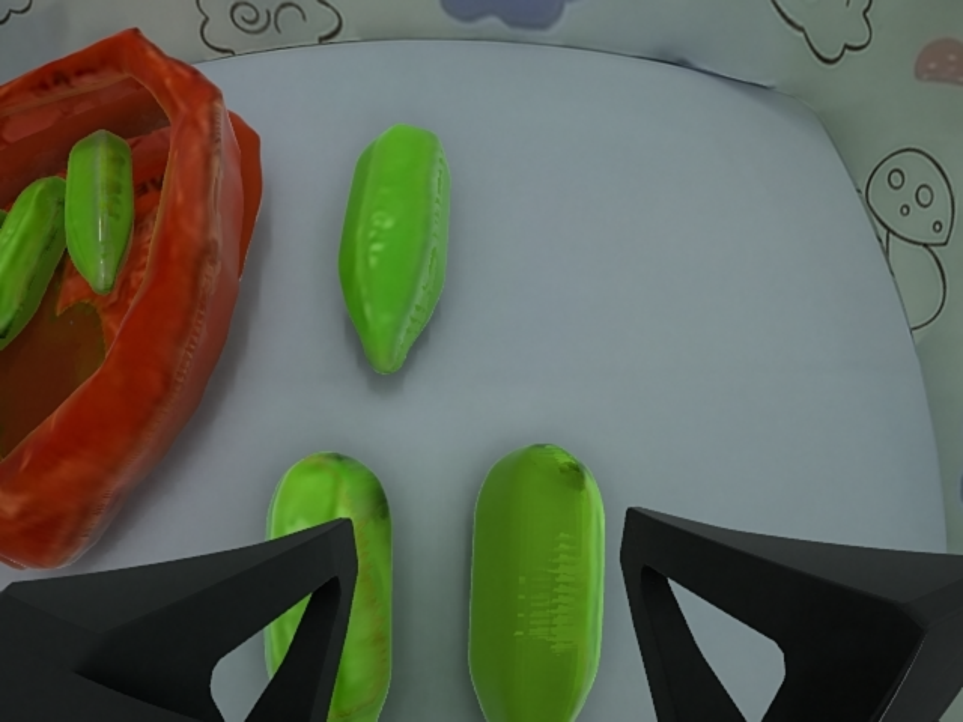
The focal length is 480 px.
Measured at the fingertips, my distance to the green elongated vegetable at x=107, y=233 is 24.1 centimeters.
Measured at the fingertips, my distance to point x=494, y=646 is 6.4 centimeters.
Measured at the fingertips, my distance to point x=80, y=288 is 27.9 centimeters.
Measured at the fingertips, my distance to point x=12, y=238 is 30.3 centimeters.
